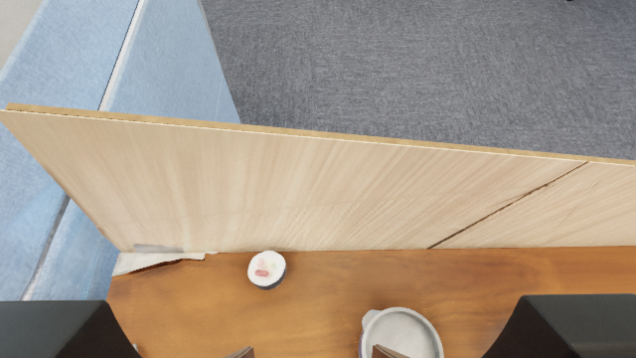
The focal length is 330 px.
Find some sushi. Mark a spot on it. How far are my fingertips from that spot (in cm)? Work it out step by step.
Where the fingertips would meet: pixel (313, 353), depth ≈ 14.7 cm
Sushi: pixel (260, 269), depth ≈ 30.4 cm
Forward = object depth - fingertip depth = 30.4 - 14.7 = 15.7 cm
Right of the fingertips ≈ -5.0 cm
Down from the fingertips ≈ 0.6 cm
Straight-line distance = sqrt(forward^2 + right^2 + down^2) = sqrt(15.7^2 + (-5.0)^2 + 0.6^2) = 16.5 cm
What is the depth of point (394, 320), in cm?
29.3
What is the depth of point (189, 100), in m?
0.66
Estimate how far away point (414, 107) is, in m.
1.36
